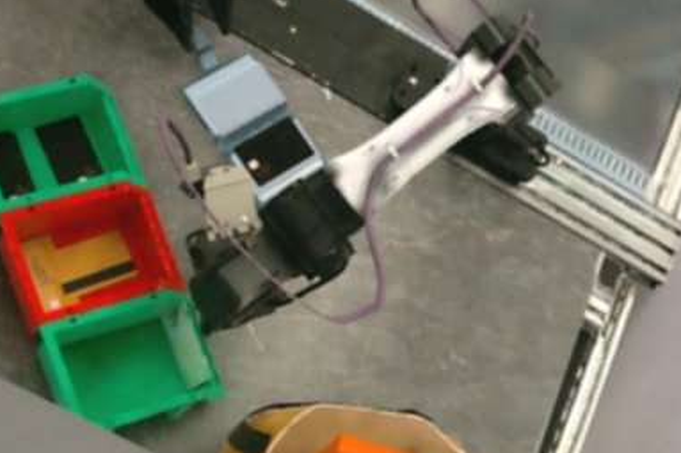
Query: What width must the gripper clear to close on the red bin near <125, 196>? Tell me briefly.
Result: Something like 0.12 metres.
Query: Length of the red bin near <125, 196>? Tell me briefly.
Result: 0.17 metres end to end.
